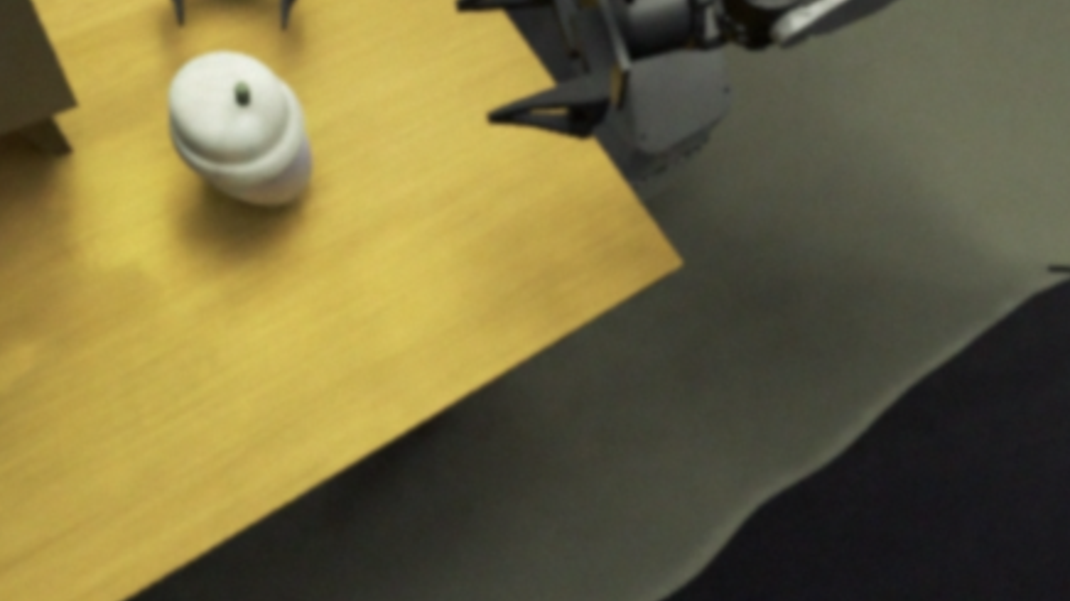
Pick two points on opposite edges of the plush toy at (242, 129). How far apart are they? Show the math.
Actual span ≈ 10.6 cm
Opposite edges: (198, 174), (286, 86)
Apparent span = sqrt((286 - 198)^2 + (174 - 86)^2) = 124 px
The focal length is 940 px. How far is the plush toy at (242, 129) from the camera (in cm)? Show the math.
Depth = focal length * actual span / apparent span = 940 * 10.6 / 124 = 80.4 cm
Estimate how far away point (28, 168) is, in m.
0.876
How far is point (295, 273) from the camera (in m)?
0.901
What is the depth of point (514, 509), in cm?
160.6
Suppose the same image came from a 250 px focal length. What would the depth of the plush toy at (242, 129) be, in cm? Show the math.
Depth = focal length * actual span / apparent span = 250 * 10.6 / 124 = 21.4 cm
